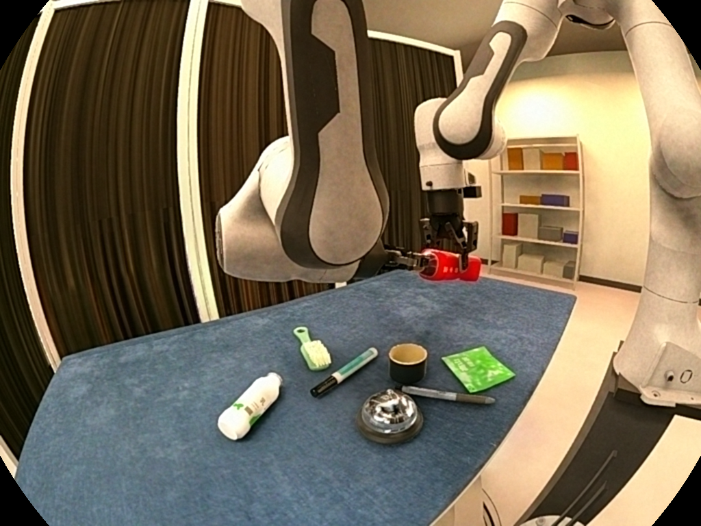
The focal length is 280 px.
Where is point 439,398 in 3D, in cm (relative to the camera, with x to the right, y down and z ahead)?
(12.3, 18.7, 33.7)

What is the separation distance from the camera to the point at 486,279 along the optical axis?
0.830 meters

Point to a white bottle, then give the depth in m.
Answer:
(235, 418), 0.268 m

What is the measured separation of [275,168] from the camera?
0.780 ft

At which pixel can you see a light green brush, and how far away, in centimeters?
[318,355], 42.7 centimeters

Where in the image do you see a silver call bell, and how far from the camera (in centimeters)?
(373, 420), 27.7 centimeters

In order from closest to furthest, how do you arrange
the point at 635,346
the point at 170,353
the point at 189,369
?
the point at 635,346 → the point at 189,369 → the point at 170,353

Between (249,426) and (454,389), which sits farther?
(454,389)

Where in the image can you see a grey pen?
[482, 399]

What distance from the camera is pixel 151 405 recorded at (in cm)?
30.6

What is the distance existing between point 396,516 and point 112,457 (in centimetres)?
34.3

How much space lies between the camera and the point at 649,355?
0.671 ft

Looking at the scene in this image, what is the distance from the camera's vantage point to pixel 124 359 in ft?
1.377

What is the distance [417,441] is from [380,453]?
47mm

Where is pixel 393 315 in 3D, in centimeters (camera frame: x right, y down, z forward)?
(10.1, 12.2, 62.8)

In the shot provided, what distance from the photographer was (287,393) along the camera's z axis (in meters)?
0.369

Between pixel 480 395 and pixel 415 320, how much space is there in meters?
0.275

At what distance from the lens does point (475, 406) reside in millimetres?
308

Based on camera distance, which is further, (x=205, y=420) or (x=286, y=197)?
(x=205, y=420)

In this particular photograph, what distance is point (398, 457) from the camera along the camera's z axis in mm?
247

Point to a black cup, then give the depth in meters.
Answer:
[410,370], 0.365 meters

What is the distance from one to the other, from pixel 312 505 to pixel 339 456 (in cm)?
7.1

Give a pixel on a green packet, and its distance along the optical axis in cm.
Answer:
(469, 368), 38.6 cm
